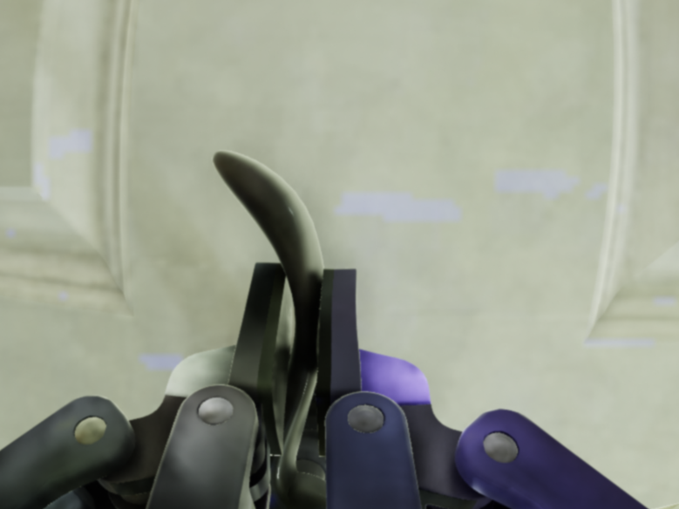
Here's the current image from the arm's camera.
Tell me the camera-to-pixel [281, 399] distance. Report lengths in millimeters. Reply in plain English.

The z-distance from the camera to pixel [281, 399] is 85 mm.

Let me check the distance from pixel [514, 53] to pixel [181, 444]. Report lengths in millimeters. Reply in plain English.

The straight-line distance between pixel [514, 53] and pixel [181, 444] is 144 mm.

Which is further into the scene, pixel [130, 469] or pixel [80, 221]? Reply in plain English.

As for pixel [130, 469] and pixel [80, 221], the farther away is pixel [80, 221].

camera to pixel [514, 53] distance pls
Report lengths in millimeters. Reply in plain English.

Pixel [514, 53] sits 131 mm from the camera.

